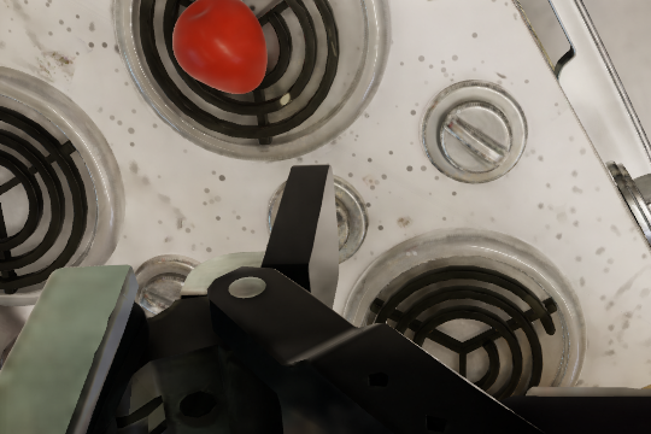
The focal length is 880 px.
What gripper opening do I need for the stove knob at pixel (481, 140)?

0.035m.

